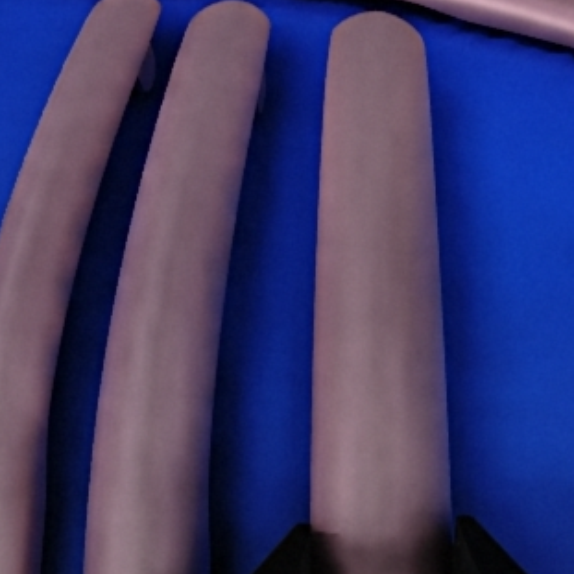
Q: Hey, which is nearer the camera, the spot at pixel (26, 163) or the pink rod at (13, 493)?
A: The pink rod at (13, 493)
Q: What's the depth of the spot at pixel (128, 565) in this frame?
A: 4.2 inches
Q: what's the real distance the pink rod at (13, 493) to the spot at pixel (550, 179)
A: 6.3 inches
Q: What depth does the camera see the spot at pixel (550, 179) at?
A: 6.0 inches
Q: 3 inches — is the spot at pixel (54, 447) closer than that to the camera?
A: No
